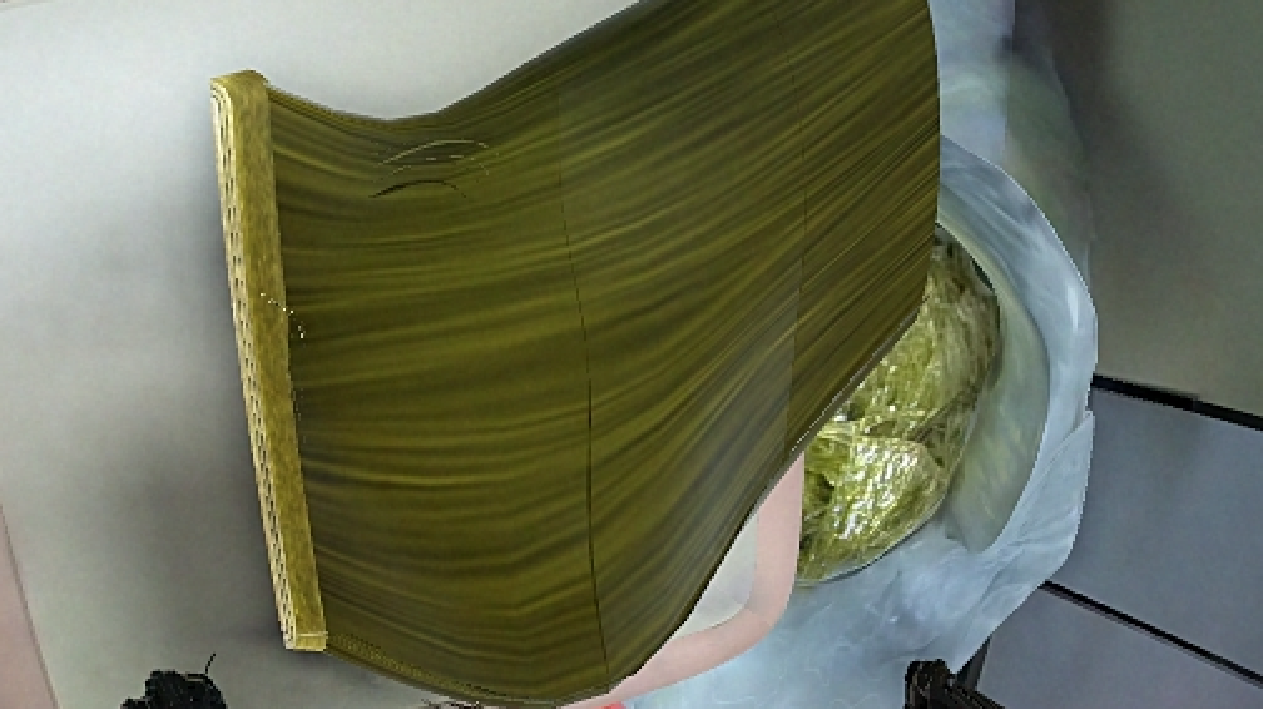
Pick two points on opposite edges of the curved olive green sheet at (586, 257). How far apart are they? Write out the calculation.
Actual size ≈ 12.3 cm
Edges: (527, 62), (694, 607)
Apparent size = sqrt((694 - 527)^2 + (607 - 62)^2) = 570 px
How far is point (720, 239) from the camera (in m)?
0.182
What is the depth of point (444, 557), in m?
0.156
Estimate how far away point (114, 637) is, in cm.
21.0
